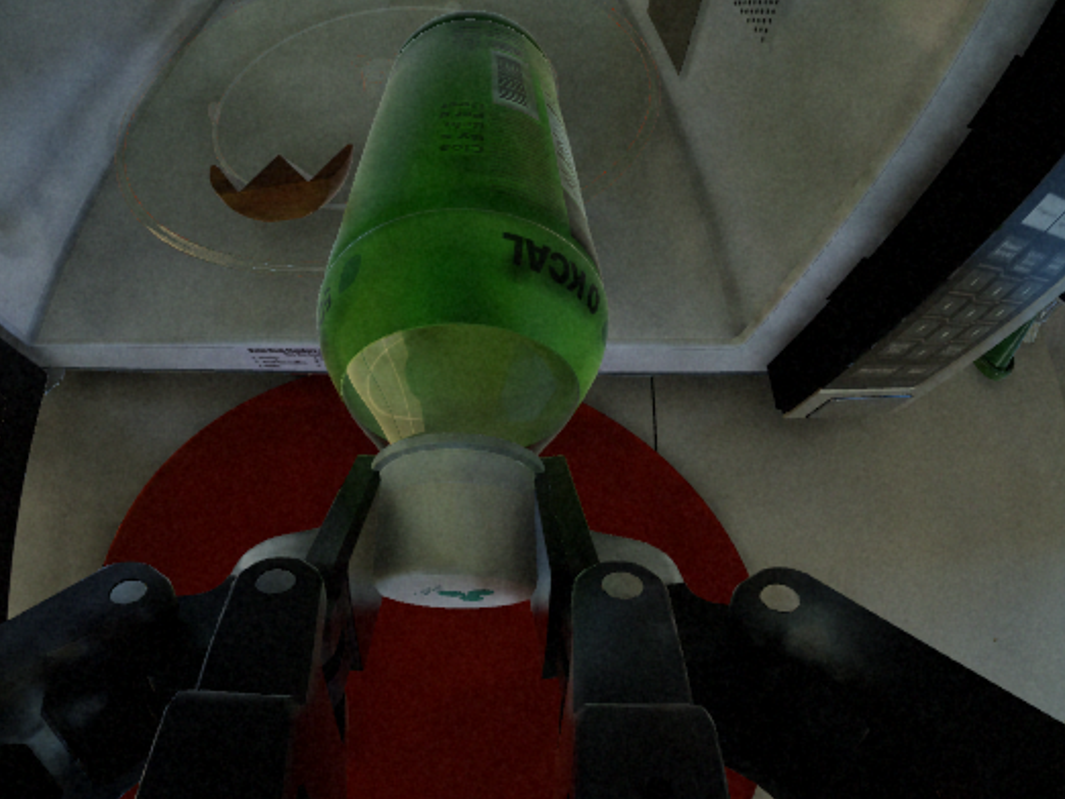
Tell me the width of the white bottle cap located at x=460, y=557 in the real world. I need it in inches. My estimate is 1.0in.
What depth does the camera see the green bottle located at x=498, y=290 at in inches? It's about 3.6in away.
